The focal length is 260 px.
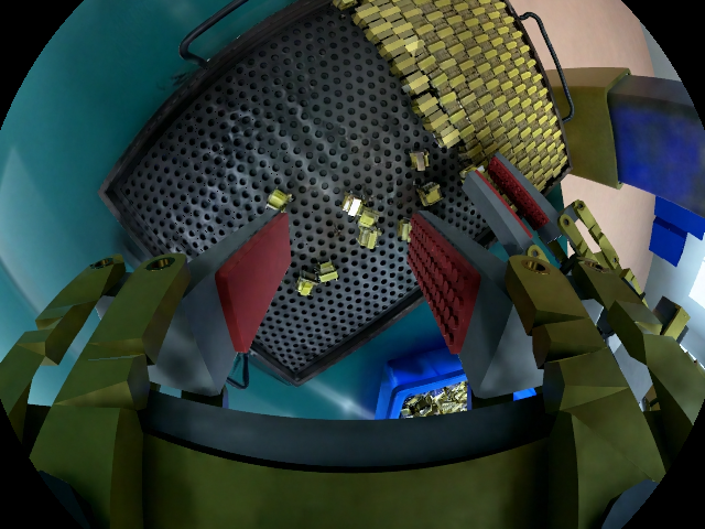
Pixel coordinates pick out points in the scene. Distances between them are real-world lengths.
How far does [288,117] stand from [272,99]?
18 mm

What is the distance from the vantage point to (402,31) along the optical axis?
0.13m

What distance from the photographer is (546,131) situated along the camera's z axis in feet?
0.63

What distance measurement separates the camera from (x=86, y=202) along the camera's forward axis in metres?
0.14

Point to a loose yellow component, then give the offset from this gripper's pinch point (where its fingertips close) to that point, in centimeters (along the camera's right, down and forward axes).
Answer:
(281,203), offset (-4.8, -3.1, 6.9)

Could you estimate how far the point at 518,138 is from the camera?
19.2 centimetres

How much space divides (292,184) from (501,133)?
0.19 meters

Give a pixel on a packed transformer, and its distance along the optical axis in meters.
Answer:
(436, 85), 0.158 meters

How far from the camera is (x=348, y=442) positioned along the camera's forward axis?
1.8 centimetres

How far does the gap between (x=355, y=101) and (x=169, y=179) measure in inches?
6.03

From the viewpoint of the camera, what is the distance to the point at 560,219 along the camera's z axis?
0.12 metres

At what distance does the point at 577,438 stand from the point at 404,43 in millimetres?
217

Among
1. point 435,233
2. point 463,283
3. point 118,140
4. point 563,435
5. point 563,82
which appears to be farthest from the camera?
point 563,82

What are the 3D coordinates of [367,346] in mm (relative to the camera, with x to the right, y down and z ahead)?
(17, 93, 283)

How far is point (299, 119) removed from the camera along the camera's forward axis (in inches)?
6.46

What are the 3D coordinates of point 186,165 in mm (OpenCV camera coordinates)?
(-125, -75, 159)

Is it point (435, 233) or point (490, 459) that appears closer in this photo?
point (490, 459)

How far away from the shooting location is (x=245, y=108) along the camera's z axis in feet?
0.50

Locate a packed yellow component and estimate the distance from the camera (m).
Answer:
(372,32), 0.131 m

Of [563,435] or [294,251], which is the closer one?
[563,435]
